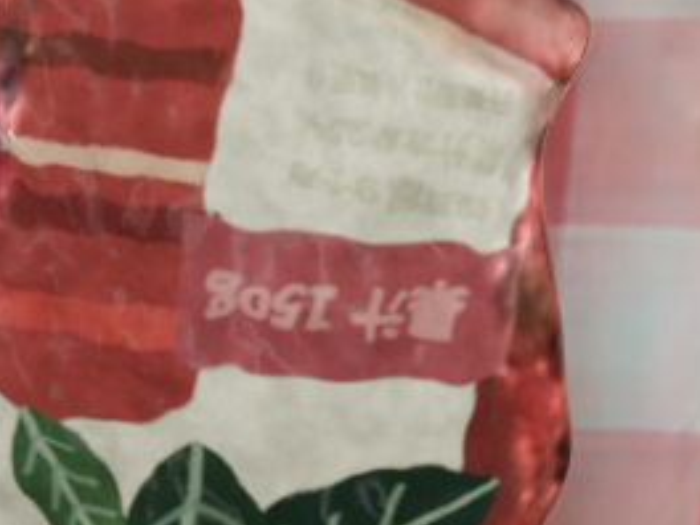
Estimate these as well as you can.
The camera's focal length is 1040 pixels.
Operator: Relative to the point at (x=422, y=340), how far back does the point at (x=635, y=250) sit (millimetres)? Just the number.
Robot: 26
Operator: Can you measure the point at (x=422, y=340) to the point at (x=295, y=17) (millimetres)? Just the number.
Robot: 44
Operator: How far into the scene is the point at (x=33, y=96), counting from the camera (millimetres)? Just the number.
Robot: 135
Operator: what depth is the point at (x=295, y=17) at
(Unit: millimetres) Just the number.
Robot: 133
Operator: Give me the range from the camera to the point at (x=422, y=430). (Unit: millimetres) Just the number.
Robot: 139
Operator: Distance of the point at (x=367, y=51) relative to the point at (x=422, y=430) (millimetres)? Just the number.
Robot: 50
Operator: Say whether the point at (x=367, y=51) is located less than 100 mm from the camera that shot this.
Robot: no
Operator: Given 330 mm, is the point at (x=375, y=385) nearer the camera than that?
Robot: yes
